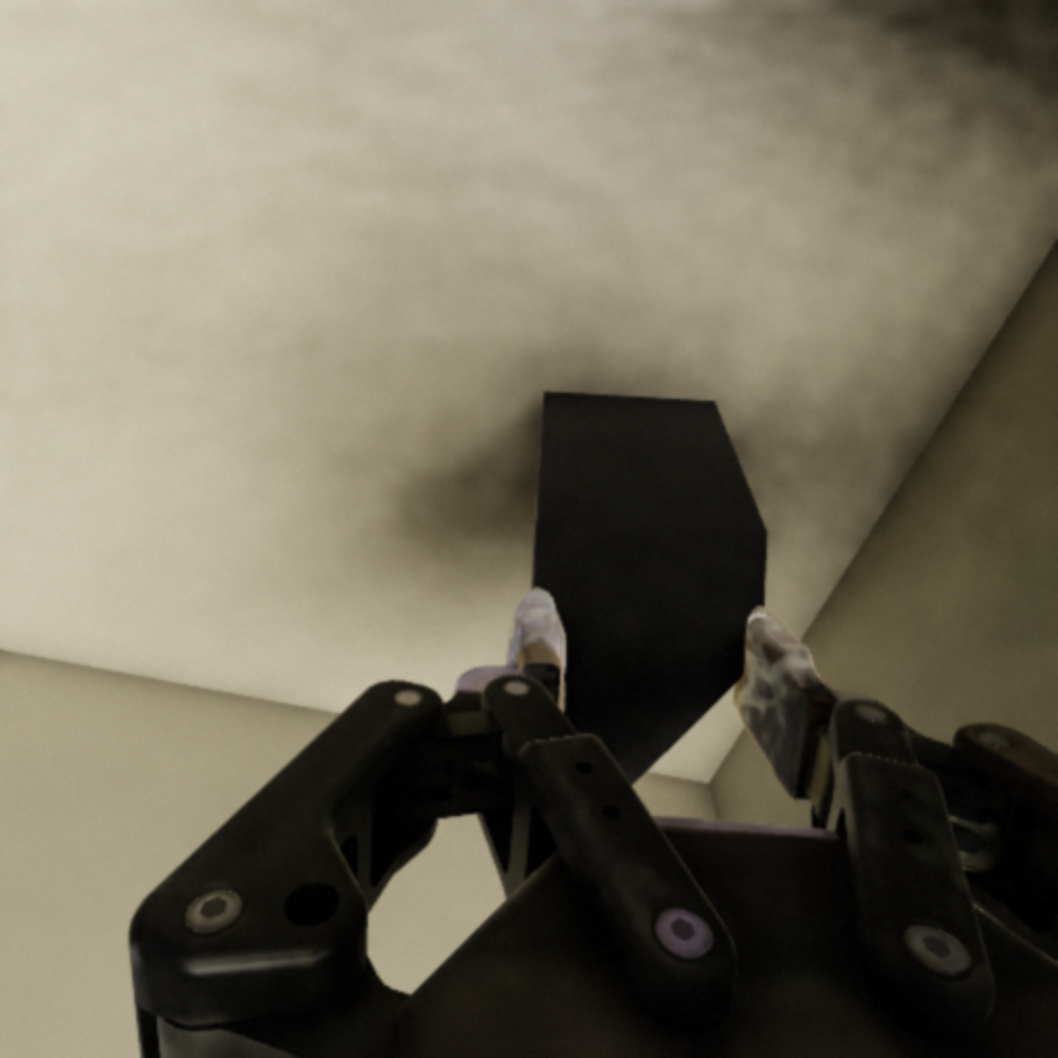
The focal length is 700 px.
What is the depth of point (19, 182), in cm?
20.4
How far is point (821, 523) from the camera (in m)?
0.264
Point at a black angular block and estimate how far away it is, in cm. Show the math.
Pixel: (614, 538)
Endpoints: (531, 584), (764, 598)
Apparent span = sqrt((764 - 531)^2 + (598 - 584)^2) = 233 px
Real span: about 5.6 cm
Distance = focal length * real span / apparent span = 700 * 5.6 / 233 = 16.8 cm
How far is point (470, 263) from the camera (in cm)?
21.5
